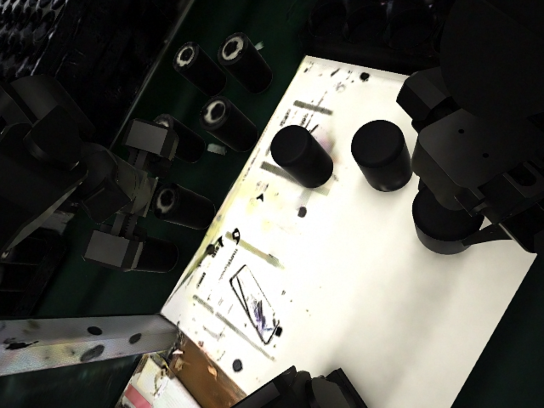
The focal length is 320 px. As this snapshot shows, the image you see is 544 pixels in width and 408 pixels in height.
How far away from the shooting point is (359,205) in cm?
44.0

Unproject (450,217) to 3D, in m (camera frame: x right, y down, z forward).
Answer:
(0.157, 0.012, 0.280)

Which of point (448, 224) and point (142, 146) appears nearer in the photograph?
point (448, 224)

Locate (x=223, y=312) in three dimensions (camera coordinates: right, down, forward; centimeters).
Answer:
(-7.6, 16.9, 49.7)

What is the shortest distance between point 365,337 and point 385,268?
0.289 ft

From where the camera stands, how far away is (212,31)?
71.8cm

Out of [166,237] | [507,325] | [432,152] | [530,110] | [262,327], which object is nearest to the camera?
[530,110]

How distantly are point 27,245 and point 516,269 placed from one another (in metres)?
0.87

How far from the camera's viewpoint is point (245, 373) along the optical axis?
0.45 metres

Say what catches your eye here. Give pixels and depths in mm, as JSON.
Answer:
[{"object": "white post", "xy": [50, 337], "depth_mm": 366}, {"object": "black cylinder", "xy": [380, 144], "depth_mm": 351}]

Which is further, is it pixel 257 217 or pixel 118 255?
pixel 257 217

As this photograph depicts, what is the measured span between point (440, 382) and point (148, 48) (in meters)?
0.83

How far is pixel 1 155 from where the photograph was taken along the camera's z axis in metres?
0.19

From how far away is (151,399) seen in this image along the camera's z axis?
516mm

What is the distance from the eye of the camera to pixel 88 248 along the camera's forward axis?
375 mm

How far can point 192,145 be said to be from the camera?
590mm

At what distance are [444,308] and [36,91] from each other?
0.47 metres

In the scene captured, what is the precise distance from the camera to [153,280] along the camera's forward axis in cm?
60.0
